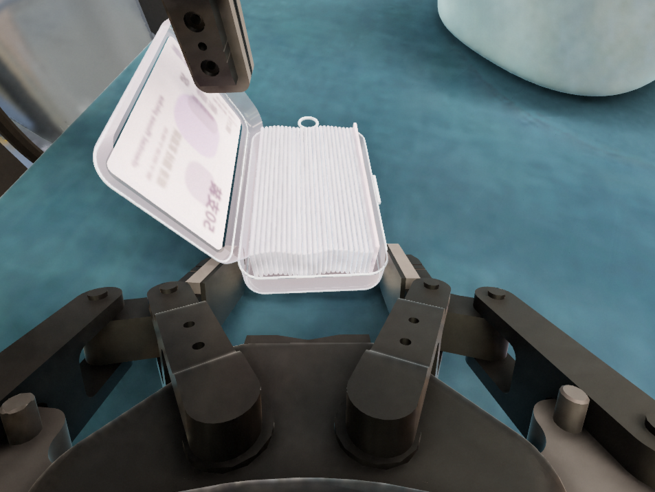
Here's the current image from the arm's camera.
1. Are the camera and the point at (148, 83) separated by more than 200 millimeters?
No
2. Please tell me the depth of the point at (444, 228) as seen from the camera.
Approximately 177 millimeters
3. Between the point at (96, 318) and the point at (343, 204), which is further from where the shot was taken?
The point at (343, 204)
4. Could you figure out which of the point at (317, 127) and the point at (200, 193) is farther away?
The point at (317, 127)
